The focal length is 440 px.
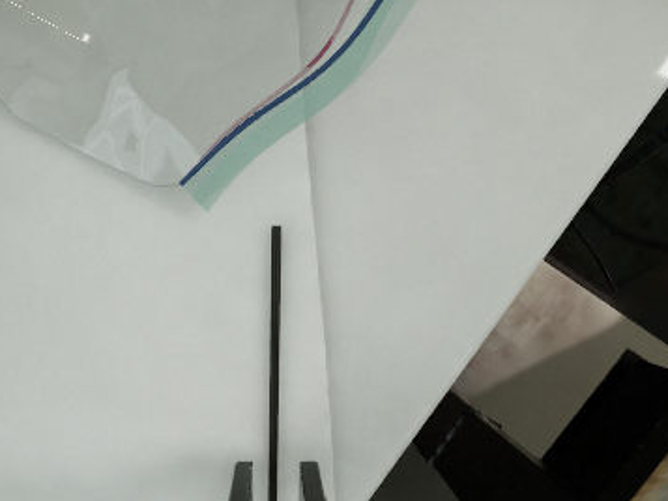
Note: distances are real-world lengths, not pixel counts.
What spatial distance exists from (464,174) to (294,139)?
2.55 inches

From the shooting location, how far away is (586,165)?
7.39 inches

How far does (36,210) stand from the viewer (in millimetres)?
154

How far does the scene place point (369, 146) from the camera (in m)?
0.175

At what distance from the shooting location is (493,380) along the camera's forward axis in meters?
1.120

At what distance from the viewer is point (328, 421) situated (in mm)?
171

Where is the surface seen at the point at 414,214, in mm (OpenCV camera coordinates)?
(28, -12, 178)

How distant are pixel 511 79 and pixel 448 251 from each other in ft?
0.209

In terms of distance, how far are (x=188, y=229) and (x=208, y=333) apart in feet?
0.133

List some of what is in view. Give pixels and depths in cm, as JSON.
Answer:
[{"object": "black straw", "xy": [274, 251], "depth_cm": 16.4}]

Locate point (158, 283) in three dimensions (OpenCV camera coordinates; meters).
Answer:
(-0.068, 0.013, 0.161)

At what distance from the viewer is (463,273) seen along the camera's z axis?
181mm

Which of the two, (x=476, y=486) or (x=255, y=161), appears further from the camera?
(x=476, y=486)

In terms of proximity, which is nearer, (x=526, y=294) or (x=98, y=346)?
(x=98, y=346)

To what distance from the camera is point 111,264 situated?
158 mm

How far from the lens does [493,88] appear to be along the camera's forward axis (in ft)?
0.595

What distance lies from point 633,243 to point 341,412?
3.927ft

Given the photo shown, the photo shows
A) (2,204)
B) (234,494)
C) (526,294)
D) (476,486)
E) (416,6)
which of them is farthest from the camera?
(526,294)
